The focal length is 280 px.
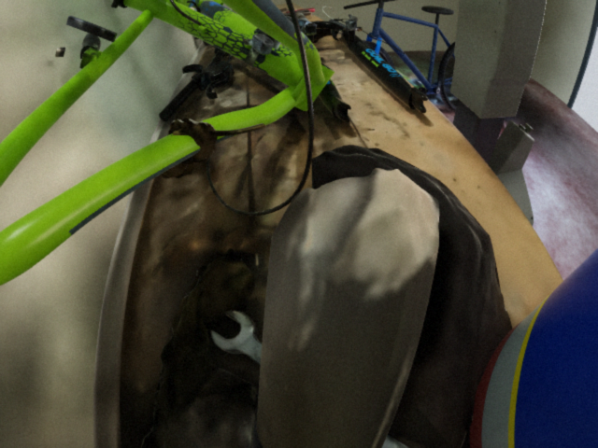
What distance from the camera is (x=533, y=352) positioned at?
0.094 metres

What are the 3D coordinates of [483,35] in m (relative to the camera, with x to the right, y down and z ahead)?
(0.452, -0.461, 0.465)

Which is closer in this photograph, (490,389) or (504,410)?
(504,410)

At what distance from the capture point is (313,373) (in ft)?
0.373

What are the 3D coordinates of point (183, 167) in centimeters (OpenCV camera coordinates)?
(-9.0, -4.4, 20.1)

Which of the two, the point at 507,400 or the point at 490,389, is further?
the point at 490,389

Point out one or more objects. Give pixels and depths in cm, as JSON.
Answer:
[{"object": "dark bicycle component", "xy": [213, 76], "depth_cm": 47.2}, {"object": "spanner", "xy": [249, 346], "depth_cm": 18.6}, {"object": "grey-brown slab", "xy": [338, 374], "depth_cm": 10.4}]

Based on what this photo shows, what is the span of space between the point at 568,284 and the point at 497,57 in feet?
2.125

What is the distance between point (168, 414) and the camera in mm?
147

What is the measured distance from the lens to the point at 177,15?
11.33 inches

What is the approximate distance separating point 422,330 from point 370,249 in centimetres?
7.6

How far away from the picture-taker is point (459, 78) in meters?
0.635

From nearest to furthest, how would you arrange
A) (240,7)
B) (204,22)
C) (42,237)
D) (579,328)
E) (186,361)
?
(579,328) → (42,237) → (240,7) → (186,361) → (204,22)

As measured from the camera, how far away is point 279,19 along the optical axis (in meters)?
0.144

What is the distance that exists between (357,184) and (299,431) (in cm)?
13.0

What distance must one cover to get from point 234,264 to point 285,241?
11.1 centimetres

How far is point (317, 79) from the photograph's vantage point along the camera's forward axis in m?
0.316

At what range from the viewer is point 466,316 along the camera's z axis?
5.76 inches
